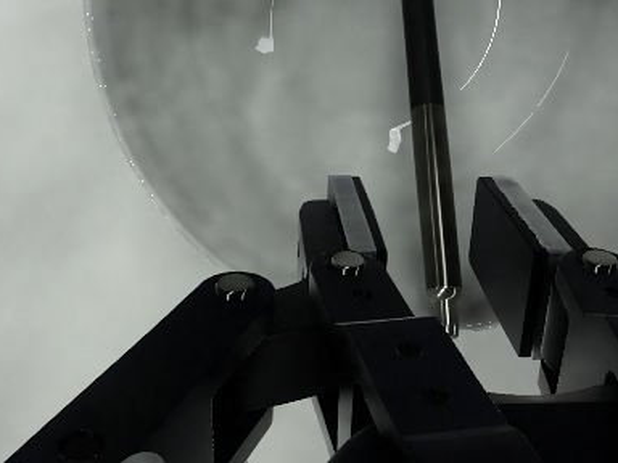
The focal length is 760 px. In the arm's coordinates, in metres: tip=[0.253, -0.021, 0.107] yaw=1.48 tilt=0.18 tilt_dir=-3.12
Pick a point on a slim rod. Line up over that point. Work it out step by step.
Slim rod: pixel (420, 13)
Where the gripper would land: (367, 161)
Offset right in the image ~ 0.009 m
Offset up in the image ~ 0.045 m
Image right, in the arm's axes = (cos(yaw), sin(yaw)) = (cos(1.48), sin(1.48)) = (0.091, 0.996)
Image up, in the arm's axes = (-sin(yaw), cos(yaw)) = (-0.996, 0.091)
Move = offset right * image right + offset up * image up = 0.009 * (0.091, 0.996) + 0.045 * (-0.996, 0.091) = (-0.044, 0.013) m
Target = tip + move = (0.253, -0.021) + (-0.044, 0.013) = (0.209, -0.008) m
Distance to move = sqrt((-0.044)**2 + 0.013**2) = 0.046 m
Lined up before the move (within 0.02 m)? 0.046 >= 0.02, so no
